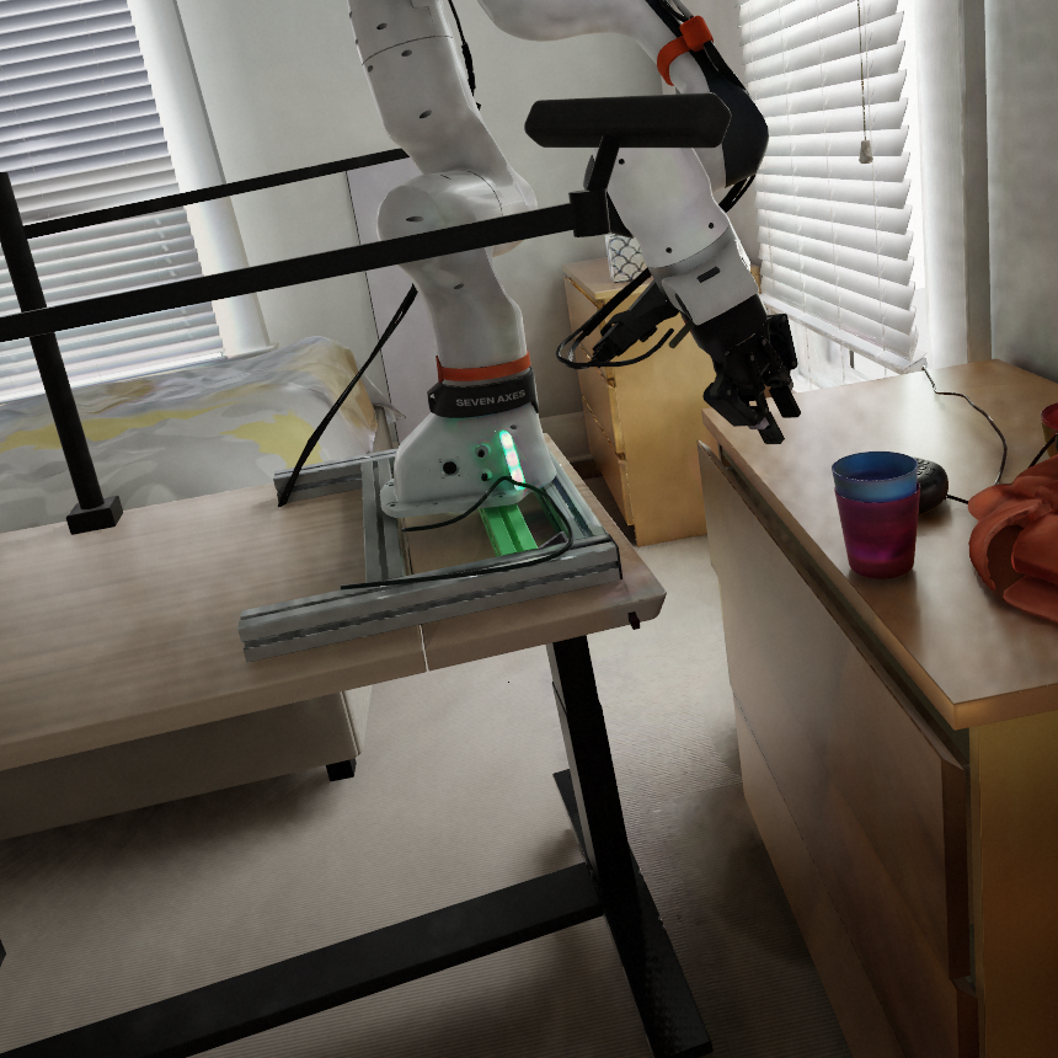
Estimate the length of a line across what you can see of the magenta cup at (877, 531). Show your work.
Actual span: about 6.5 cm
Endpoints: (842, 534), (916, 529)
Apparent span = sqrt((916 - 842)^2 + (534 - 529)^2) = 74 px
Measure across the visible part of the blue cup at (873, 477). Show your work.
Actual span: about 7.3 cm
Endpoints: (833, 477), (917, 477)
Apparent span = 917 - 833 = 84 px
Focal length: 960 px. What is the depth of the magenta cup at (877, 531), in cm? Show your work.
Depth = focal length * actual span / apparent span = 960 * 6.5 / 74 = 84.3 cm
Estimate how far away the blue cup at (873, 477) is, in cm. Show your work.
Depth = focal length * actual span / apparent span = 960 * 7.3 / 84 = 83.4 cm
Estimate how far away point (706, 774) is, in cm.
185.1
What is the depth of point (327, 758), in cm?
186.4
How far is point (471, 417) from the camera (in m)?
1.151
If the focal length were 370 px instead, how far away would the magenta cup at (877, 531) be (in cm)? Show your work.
Depth = focal length * actual span / apparent span = 370 * 6.5 / 74 = 32.5 cm
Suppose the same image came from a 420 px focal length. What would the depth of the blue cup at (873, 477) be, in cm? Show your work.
Depth = focal length * actual span / apparent span = 420 * 7.3 / 84 = 36.5 cm
